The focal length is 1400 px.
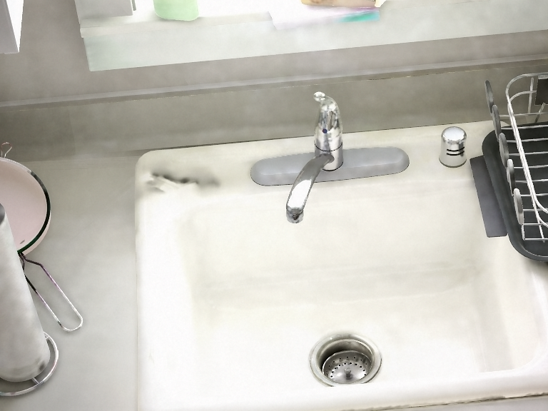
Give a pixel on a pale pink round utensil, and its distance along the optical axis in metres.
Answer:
(23, 209), 2.242 metres

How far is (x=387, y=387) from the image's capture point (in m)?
1.957

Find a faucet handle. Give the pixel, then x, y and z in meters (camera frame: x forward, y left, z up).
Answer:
(324, 119), at (2.179, -0.078, 0.134)

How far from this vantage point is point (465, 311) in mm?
2302

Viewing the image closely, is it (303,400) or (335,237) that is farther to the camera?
(335,237)

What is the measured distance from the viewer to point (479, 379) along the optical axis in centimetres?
195.7

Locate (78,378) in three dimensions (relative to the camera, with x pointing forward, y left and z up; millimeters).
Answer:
(2017, 282, -249)

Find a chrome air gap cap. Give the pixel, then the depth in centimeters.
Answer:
[455,135], 223.0 centimeters

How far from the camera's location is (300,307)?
7.634ft

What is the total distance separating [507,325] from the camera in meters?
2.200

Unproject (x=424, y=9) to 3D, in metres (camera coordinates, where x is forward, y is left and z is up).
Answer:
(2.191, -0.236, 0.306)

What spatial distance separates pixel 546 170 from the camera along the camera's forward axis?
2.228 metres

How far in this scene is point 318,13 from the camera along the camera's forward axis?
84.42 inches

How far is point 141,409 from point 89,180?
18.86 inches

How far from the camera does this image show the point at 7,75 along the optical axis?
88.84 inches

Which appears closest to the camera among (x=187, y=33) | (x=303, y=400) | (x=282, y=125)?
(x=303, y=400)

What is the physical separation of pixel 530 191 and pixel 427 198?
19.7 centimetres

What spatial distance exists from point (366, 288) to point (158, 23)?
563mm

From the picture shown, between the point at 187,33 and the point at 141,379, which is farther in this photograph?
the point at 187,33

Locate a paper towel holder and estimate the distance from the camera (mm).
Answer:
(56, 361), 2033 mm

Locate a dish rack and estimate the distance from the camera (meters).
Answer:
(522,162), 2.153 meters
